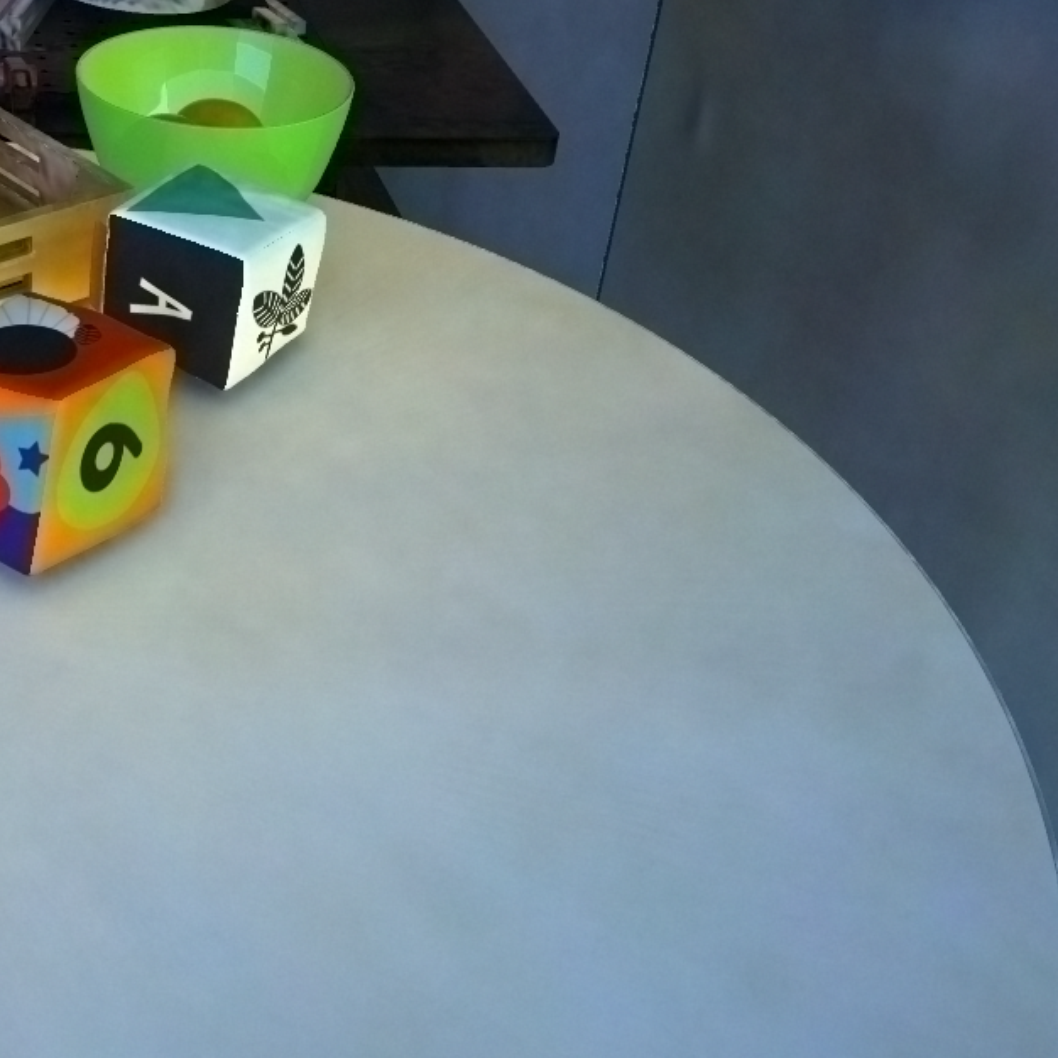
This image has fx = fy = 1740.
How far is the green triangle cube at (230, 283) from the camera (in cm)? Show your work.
Actual size ~ 11.5 cm
Edges: (92, 233), (307, 312)
Size in the image = sqrt((307 - 92)**2 + (312 - 233)**2) = 229 px
Depth = focal length * actual size / size in the image = 1740 * 11.5 / 229 = 87.4 cm
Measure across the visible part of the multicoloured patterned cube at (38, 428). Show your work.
Actual size ~ 11.7 cm
Edges: (25, 576), (50, 297)
Size in the image = sqrt((50 - 25)**2 + (576 - 297)**2) = 280 px
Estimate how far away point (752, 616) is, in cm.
71.7
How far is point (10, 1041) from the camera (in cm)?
51.6
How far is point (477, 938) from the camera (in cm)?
56.2
